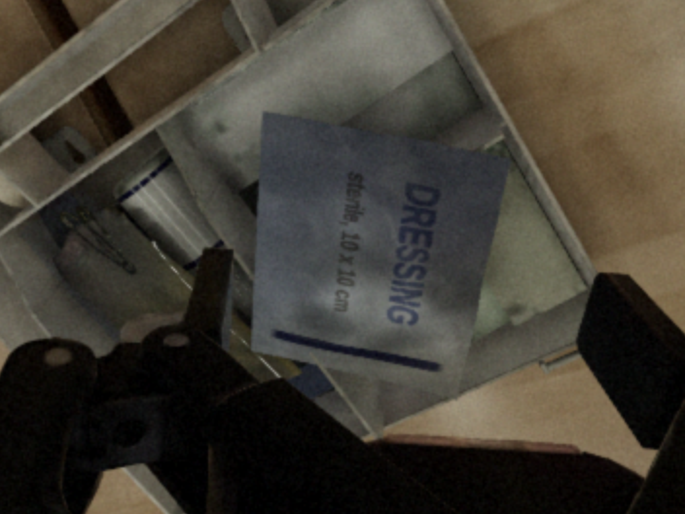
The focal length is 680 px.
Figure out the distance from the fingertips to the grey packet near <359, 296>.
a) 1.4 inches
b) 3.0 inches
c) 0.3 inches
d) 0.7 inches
b

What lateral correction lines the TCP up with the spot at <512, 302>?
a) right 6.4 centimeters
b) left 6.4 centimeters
a

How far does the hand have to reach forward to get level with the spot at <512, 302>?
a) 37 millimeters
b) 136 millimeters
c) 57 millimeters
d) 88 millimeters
d

